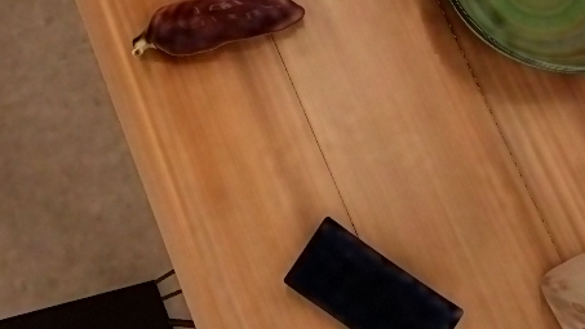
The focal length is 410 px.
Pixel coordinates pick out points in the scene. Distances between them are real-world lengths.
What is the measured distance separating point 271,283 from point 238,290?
2.8 centimetres

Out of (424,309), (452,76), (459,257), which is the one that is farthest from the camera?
(452,76)

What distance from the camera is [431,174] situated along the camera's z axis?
1.117 feet

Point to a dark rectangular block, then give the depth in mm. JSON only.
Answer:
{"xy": [355, 294], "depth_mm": 301}

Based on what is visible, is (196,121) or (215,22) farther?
(196,121)

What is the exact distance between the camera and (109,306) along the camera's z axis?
1.971 feet

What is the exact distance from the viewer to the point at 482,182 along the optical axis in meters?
0.337

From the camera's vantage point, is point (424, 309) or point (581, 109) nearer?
point (424, 309)

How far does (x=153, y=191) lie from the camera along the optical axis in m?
0.354

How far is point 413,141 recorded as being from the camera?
1.137ft

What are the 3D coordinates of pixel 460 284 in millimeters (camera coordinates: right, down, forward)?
(138, 99, 323)

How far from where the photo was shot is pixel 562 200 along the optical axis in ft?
1.080

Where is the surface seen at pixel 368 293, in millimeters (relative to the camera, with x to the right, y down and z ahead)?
(58, 98, 301)

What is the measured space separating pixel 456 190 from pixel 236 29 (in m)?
0.227

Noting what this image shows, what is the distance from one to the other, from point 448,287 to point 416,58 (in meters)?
0.198

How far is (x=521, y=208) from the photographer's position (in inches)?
13.01

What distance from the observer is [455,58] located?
35.7cm

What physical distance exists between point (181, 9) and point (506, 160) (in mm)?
294
